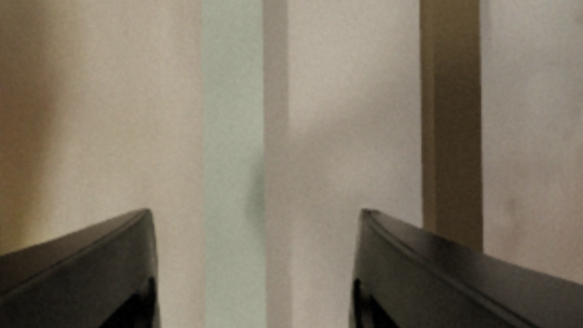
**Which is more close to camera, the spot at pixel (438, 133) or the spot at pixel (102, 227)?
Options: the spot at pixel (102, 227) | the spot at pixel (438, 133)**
the spot at pixel (102, 227)

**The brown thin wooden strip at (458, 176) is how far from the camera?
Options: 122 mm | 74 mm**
122 mm

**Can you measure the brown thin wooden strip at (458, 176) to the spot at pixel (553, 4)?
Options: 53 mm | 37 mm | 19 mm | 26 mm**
53 mm

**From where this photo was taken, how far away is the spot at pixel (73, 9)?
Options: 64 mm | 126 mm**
126 mm

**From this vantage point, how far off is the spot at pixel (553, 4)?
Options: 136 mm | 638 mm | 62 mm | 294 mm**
136 mm

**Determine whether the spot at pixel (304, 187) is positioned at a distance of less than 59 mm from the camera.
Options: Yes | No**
No

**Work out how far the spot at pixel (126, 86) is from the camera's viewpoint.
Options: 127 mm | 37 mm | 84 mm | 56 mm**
127 mm

